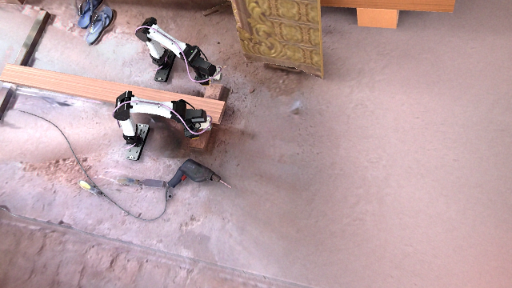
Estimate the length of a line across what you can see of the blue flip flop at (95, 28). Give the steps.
Actual size ≈ 24.1 cm
Opposite edges: (86, 40), (111, 9)
Apparent size = sqrt((111 - 86)^2 + (40 - 9)^2) = 40 px
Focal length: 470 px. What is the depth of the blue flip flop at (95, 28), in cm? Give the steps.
Depth = focal length * actual size / apparent size = 470 * 24.1 / 40 = 283.2 cm
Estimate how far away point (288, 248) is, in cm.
206.4
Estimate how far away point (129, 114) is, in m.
2.103
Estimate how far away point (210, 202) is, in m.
2.238
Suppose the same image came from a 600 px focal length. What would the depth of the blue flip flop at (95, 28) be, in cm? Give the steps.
Depth = focal length * actual size / apparent size = 600 * 24.1 / 40 = 361.5 cm
